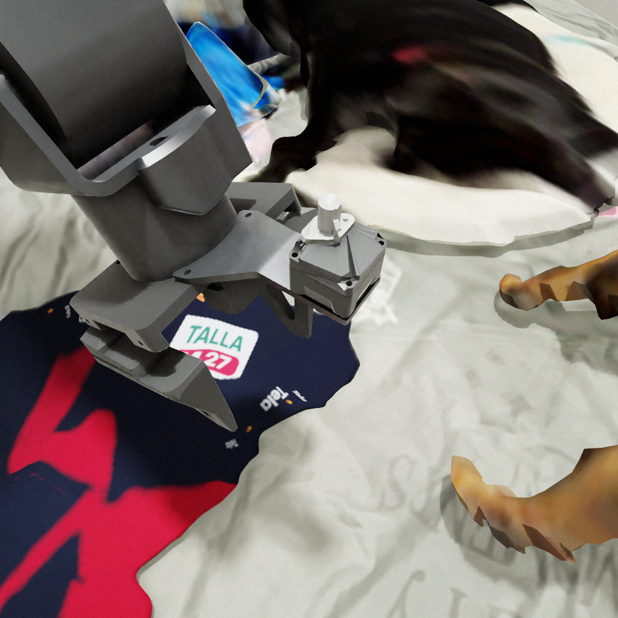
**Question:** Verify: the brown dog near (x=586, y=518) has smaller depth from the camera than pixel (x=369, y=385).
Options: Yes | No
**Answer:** Yes

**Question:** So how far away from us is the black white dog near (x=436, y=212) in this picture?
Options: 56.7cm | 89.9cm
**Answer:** 56.7cm

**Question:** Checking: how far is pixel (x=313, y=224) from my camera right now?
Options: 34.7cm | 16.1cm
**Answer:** 16.1cm

